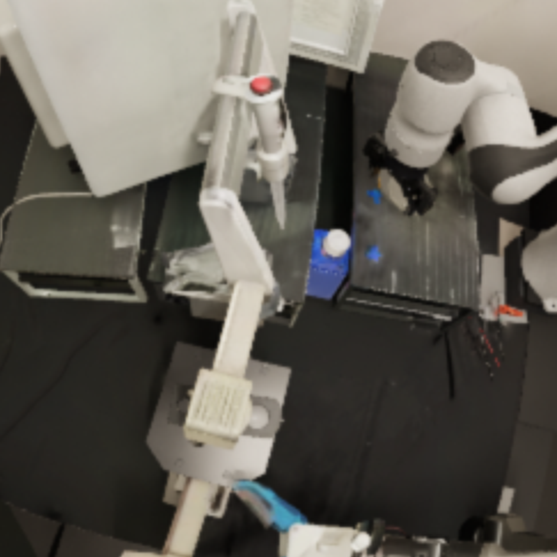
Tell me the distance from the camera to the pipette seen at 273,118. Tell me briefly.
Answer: Around 44.2 centimetres.
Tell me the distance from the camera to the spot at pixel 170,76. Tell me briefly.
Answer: Around 57.0 centimetres.
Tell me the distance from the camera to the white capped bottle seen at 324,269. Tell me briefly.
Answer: Around 80.0 centimetres.
